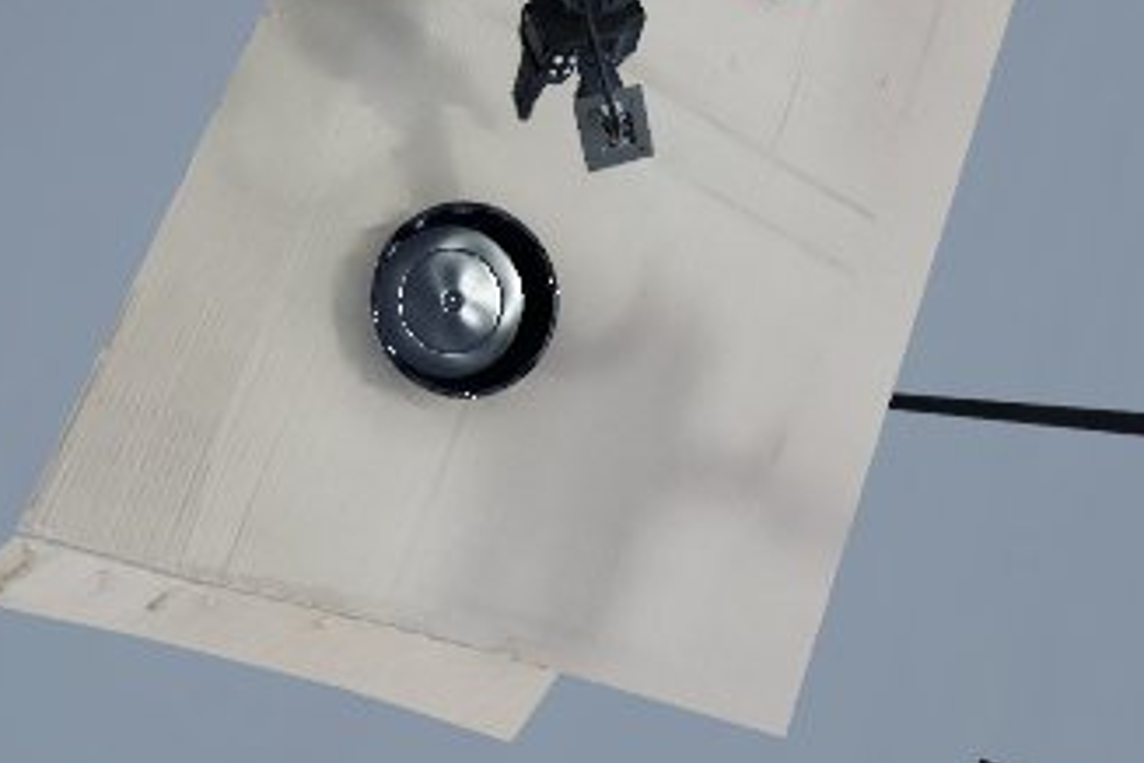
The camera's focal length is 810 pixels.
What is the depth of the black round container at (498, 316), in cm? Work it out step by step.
Physical size: about 14.2 cm
Opposite edges: (395, 231), (531, 367)
Size in pixels = sqrt((531 - 395)^2 + (367 - 231)^2) = 192 px
Distance from the camera = focal length * physical size / size in pixels = 810 * 14.2 / 192 = 59.9 cm
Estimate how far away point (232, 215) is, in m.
0.569
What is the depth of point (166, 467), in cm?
55.2
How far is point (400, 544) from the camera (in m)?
0.609
